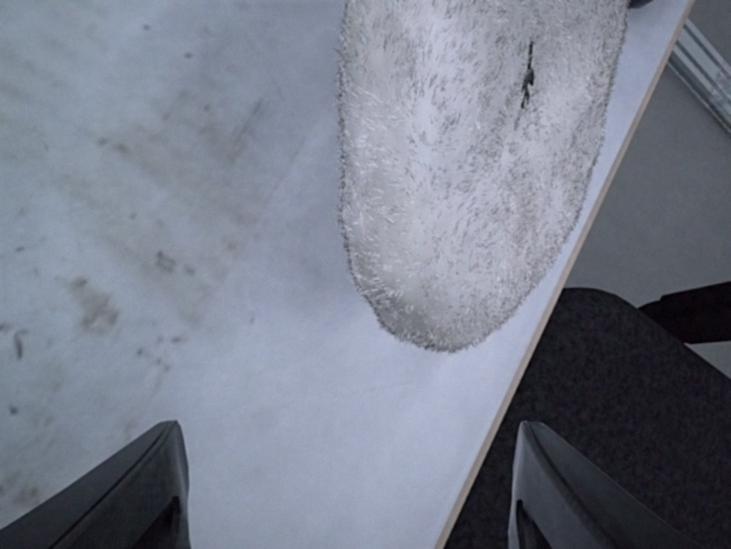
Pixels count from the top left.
Question: Give me the direct distance from the surface at (404, 117) to the surface at (115, 479). A rough figure will do. Say it as you would aloud.
Answer: eight centimetres

Question: how far away is the surface at (583, 475) from the camera in this shot
A rough figure will do. Say it as you would aloud.
Answer: eight centimetres

Question: Depth comparison between the surface at (579, 182) and the surface at (404, 117): which is farther?
Answer: the surface at (579, 182)

Question: What's the camera's distance to the surface at (601, 447)? A rough figure will do. Say it as you would aloud.
Answer: fifty-five centimetres

